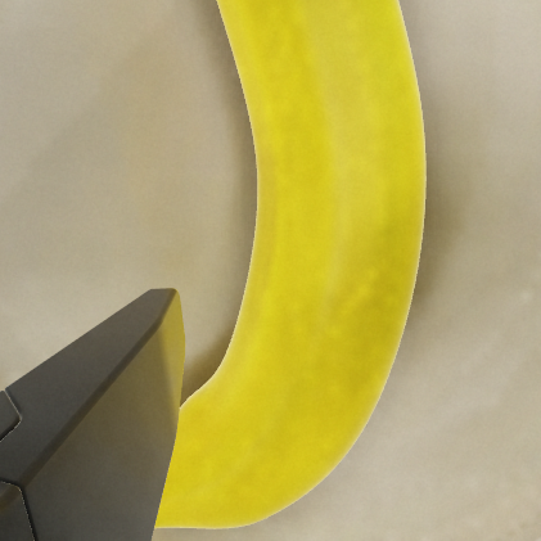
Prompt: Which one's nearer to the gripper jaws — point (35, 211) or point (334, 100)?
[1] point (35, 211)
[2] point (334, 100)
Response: [2]

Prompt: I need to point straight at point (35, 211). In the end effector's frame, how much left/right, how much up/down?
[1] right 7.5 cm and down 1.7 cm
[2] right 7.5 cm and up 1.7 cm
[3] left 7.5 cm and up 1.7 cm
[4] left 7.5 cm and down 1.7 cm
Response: [4]

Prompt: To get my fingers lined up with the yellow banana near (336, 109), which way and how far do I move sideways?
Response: Left 0.3 cm

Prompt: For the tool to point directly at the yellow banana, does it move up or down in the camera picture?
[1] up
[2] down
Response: [1]

